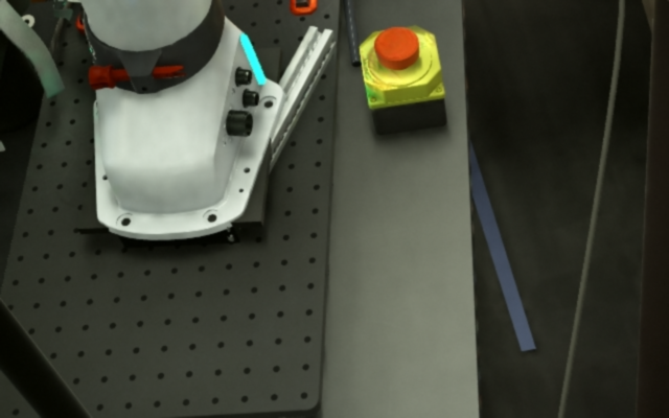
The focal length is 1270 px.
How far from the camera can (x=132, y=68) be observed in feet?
3.497

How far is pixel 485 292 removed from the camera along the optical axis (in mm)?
2128

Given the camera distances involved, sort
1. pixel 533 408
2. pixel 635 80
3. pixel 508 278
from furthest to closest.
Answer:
pixel 635 80 > pixel 508 278 > pixel 533 408

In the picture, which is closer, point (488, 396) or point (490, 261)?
point (488, 396)

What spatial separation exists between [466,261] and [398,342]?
3.81 inches

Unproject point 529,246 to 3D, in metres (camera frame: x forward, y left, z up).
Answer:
(2.164, -0.333, -0.063)

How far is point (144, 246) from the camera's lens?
3.815 ft

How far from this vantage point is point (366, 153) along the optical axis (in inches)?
47.31

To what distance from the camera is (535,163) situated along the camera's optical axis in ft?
7.404

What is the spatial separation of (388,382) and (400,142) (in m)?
0.250

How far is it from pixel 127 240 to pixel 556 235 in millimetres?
1158

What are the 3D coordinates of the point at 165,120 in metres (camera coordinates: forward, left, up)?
(1.089, 0.145, 0.076)

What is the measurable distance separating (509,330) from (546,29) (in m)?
0.654

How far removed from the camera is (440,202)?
115.7cm

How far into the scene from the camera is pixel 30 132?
4.231 ft

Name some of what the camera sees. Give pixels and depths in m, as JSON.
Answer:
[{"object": "emergency stop button", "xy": [401, 70], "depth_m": 1.152}]

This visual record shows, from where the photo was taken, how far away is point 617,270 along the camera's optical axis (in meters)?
2.108

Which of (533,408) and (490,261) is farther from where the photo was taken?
(490,261)
